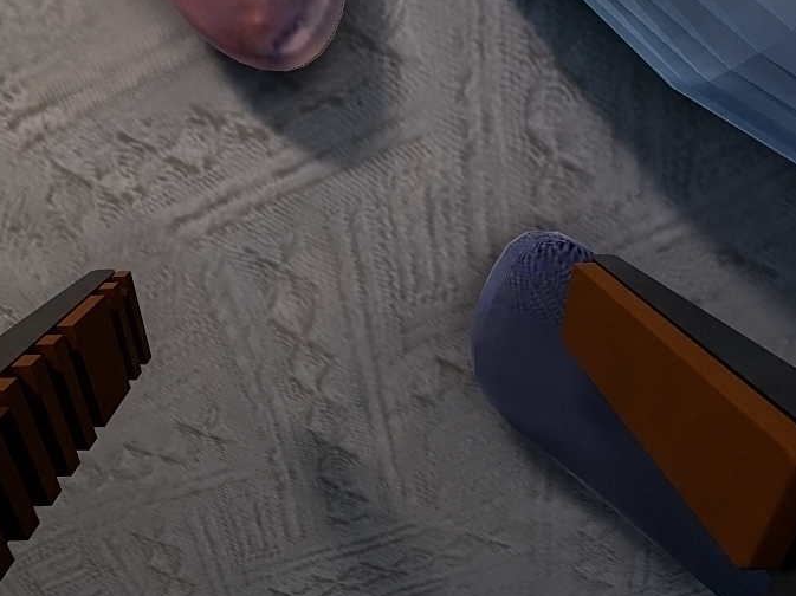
(1) Is point 697,564 beyond where the jaws end up after a 0.031 metres advance along their pointing direction?
Solution: Nope.
(2) Should the TCP slide left or right to align with point 697,564?
Solution: From what I can see, right.
(3) In image space from the wrist cam, does the gripper go up or down toward point 697,564?
Solution: Down, in the image.
